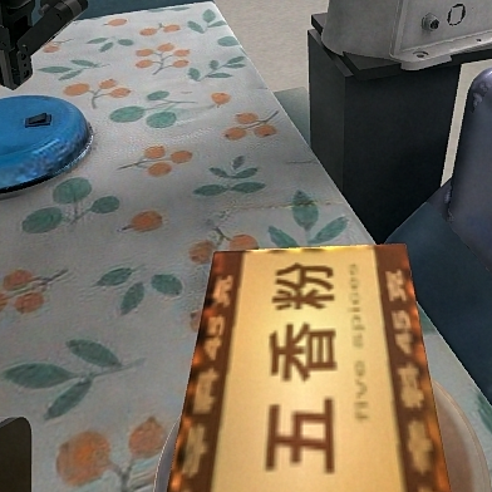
gap fingertips the blue desk lamp near (10, 144) (inches):
17.2
gap fingertips the surface at (34, 476) (inches):
8.6
gap fingertips the surface at (73, 254) (inches):
12.8
gap fingertips the surface at (212, 319) (inches):
1.9
